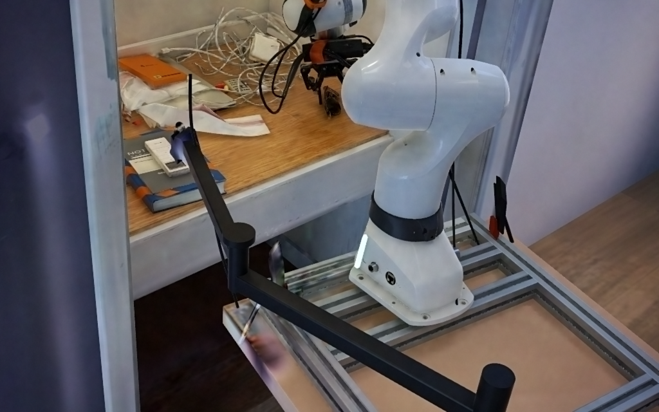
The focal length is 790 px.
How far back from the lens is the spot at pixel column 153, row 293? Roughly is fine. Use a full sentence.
The spot at pixel column 153, row 293 sits 2.4 m from the camera.

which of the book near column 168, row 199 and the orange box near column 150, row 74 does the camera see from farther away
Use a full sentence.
Of the pair the book near column 168, row 199 and the orange box near column 150, row 74, the one farther out is the orange box.

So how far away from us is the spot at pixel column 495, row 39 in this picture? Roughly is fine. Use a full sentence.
From where the picture was taken, the spot at pixel column 495, row 39 is about 1.7 m away.

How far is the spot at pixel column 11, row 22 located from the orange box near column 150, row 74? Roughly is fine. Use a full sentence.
A string stretched from the spot at pixel column 11, row 22 to the orange box near column 150, row 74 would measure 0.9 m.

